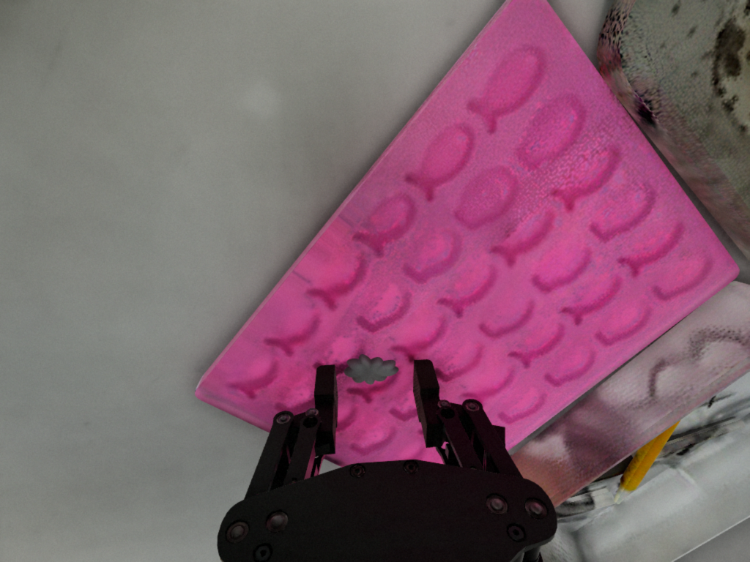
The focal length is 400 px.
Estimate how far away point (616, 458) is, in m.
0.176
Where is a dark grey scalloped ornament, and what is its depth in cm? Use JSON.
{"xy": [367, 366], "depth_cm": 17.5}
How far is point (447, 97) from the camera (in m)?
0.131
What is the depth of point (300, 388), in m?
0.182
